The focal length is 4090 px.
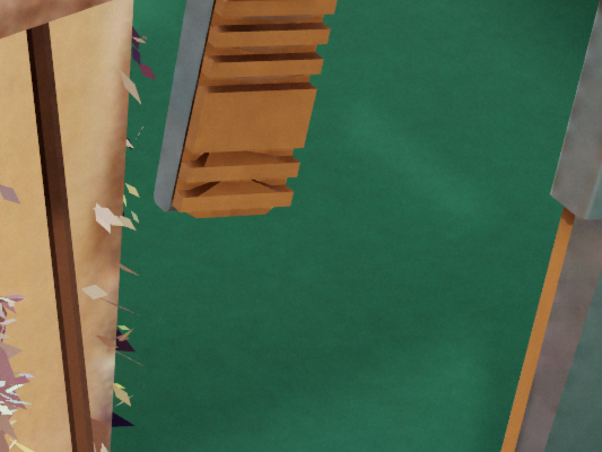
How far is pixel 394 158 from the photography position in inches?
26.43

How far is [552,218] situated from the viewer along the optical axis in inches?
25.81

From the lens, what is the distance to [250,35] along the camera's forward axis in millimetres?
491

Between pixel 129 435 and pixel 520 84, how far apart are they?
127 mm

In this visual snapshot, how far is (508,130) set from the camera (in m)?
0.680

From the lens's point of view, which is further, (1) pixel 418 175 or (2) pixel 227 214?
(1) pixel 418 175

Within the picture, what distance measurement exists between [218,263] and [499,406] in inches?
2.29

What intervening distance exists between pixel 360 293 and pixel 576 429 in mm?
196

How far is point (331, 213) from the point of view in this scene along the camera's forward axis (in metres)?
0.656

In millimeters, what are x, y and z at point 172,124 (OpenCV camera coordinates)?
(-16, -12, 499)

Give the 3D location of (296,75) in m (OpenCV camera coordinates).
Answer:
(-0.001, -0.018, 0.498)

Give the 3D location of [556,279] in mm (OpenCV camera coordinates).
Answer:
(27, 6, 436)

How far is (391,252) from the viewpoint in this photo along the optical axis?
2.117 feet

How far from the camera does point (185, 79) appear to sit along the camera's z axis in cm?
49.6

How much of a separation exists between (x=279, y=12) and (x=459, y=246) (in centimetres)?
16.0

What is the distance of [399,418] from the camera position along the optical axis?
0.604 metres

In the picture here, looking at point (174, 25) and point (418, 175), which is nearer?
point (418, 175)

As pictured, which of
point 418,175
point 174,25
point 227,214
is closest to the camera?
point 227,214

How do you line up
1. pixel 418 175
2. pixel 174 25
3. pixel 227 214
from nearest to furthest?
pixel 227 214 < pixel 418 175 < pixel 174 25

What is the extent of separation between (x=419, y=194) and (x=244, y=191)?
6.35 inches

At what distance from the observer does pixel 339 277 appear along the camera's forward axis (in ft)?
2.094
